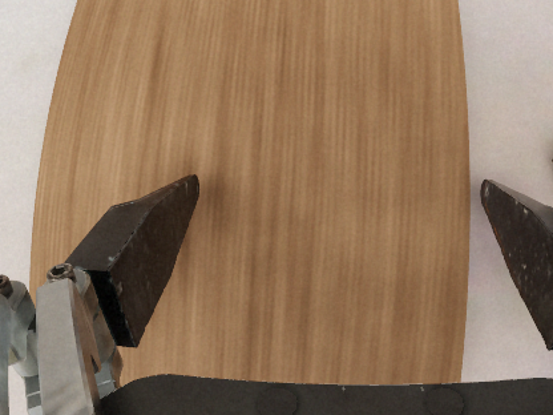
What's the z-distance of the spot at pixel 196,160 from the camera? 13.6 centimetres
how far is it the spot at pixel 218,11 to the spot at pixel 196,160 5.7 centimetres
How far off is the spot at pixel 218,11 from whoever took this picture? 14.3 centimetres
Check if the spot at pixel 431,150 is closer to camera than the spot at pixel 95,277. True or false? False
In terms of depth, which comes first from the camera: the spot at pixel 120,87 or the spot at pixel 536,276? The spot at pixel 536,276
